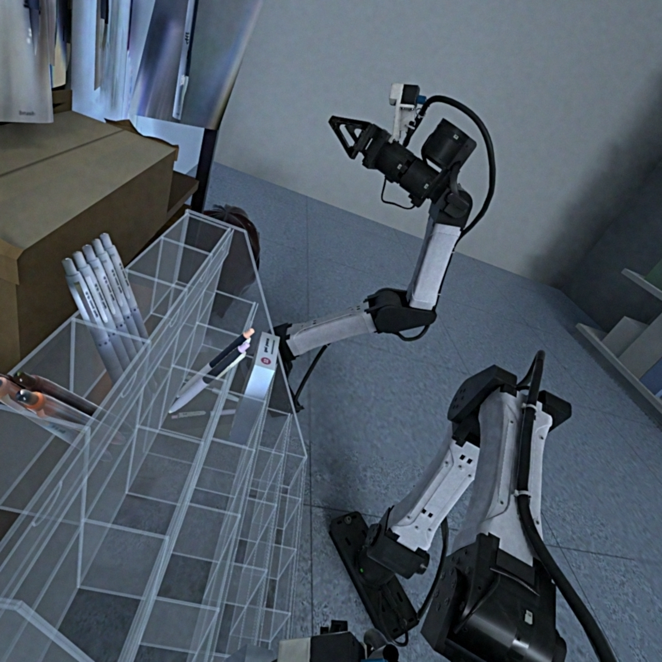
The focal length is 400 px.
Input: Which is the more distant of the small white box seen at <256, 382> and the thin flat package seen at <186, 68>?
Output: Between the thin flat package seen at <186, 68> and the small white box seen at <256, 382>, the one that lies farther from the camera is the thin flat package.
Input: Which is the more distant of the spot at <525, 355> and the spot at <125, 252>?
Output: Between the spot at <125, 252> and the spot at <525, 355>, the one that lies farther from the camera is the spot at <525, 355>.
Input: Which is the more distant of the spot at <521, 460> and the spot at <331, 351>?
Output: Between the spot at <331, 351> and the spot at <521, 460>, the one that lies farther from the camera is the spot at <331, 351>.
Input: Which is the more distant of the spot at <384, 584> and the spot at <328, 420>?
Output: Between the spot at <328, 420> and the spot at <384, 584>, the one that lies farther from the camera is the spot at <328, 420>.
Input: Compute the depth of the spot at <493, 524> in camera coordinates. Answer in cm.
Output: In camera coordinates, the spot at <493, 524> has a depth of 32.7 cm.
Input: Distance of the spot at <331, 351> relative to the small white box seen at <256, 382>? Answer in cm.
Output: The small white box seen at <256, 382> and the spot at <331, 351> are 69.4 cm apart.
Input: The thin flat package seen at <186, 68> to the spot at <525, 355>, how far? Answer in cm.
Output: As the crow flies, the thin flat package seen at <186, 68> to the spot at <525, 355> is 161.2 cm.
